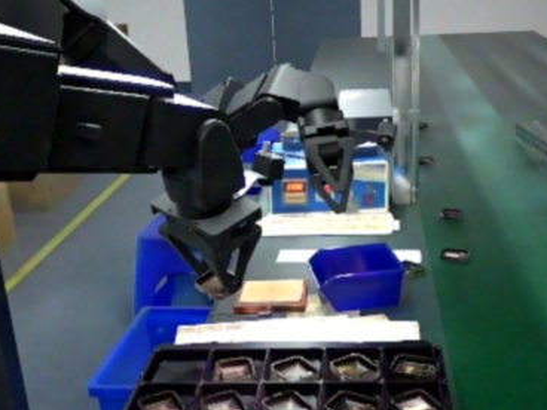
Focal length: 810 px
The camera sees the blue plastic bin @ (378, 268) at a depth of 127 cm.
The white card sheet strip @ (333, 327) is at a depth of 112 cm.
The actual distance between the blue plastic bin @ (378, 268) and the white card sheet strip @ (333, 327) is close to 18 cm.
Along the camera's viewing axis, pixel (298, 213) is 158 cm out.
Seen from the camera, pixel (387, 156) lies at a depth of 203 cm.
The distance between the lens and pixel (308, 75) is 122 cm.
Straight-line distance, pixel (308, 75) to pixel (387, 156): 84 cm.
